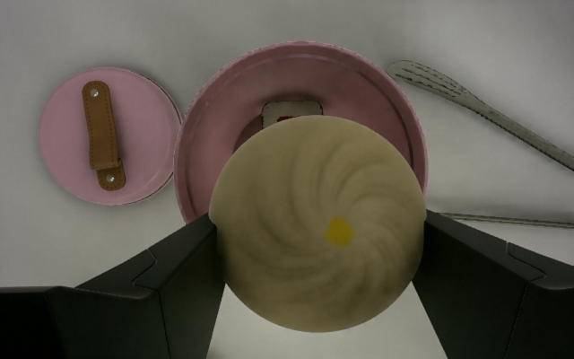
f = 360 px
- the pink lid at [133, 130] distance from viewpoint: 27.4 cm.
- pixel [13, 61] distance from viewpoint: 29.1 cm.
- pixel [213, 259] distance from viewpoint: 8.7 cm.
- pixel [25, 284] distance from viewpoint: 30.1 cm.
- pixel [475, 172] distance from viewpoint: 30.1 cm.
- pixel [343, 223] distance from viewpoint: 7.8 cm.
